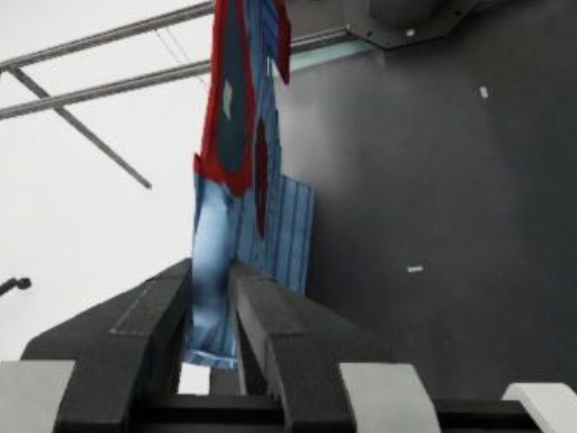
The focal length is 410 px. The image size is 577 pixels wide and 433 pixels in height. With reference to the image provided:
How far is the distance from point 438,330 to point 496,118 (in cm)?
31.9

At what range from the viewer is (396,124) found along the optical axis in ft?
2.225

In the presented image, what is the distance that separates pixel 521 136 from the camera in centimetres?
63.2

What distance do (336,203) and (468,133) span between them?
210 millimetres

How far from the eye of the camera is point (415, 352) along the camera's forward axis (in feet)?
1.803

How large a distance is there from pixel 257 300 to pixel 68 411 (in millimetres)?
52

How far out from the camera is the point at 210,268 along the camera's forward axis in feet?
0.445

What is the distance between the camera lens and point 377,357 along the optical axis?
3.20 inches

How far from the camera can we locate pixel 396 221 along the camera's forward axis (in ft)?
2.032

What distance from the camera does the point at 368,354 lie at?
0.082m

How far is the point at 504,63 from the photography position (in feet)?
2.238

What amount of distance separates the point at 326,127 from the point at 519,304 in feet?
1.208

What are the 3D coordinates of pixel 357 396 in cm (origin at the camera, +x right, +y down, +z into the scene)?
(1.0, 3.1, 7.2)

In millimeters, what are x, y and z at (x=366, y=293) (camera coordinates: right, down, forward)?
(98, 108, 589)

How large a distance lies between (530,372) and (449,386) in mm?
88

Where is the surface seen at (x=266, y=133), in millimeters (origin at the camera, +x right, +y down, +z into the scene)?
(-25, -74, 370)

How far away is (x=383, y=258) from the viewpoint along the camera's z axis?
1.977ft

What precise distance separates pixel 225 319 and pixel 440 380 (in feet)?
1.401
